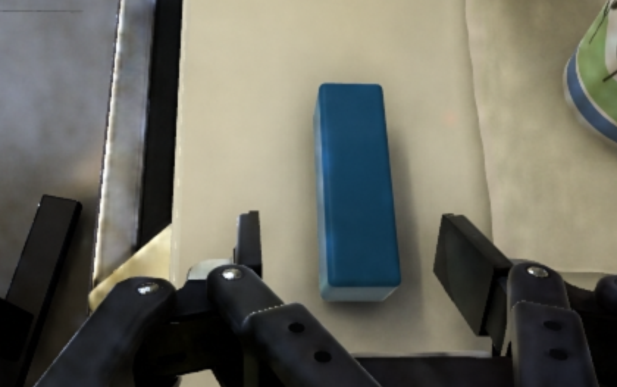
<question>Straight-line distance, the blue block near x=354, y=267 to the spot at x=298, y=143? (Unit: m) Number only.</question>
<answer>0.065</answer>
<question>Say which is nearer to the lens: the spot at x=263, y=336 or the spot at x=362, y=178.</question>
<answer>spot at x=263, y=336</answer>
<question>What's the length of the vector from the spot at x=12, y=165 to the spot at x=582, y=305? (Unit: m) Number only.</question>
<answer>1.223</answer>
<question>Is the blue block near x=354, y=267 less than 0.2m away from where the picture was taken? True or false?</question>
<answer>true</answer>
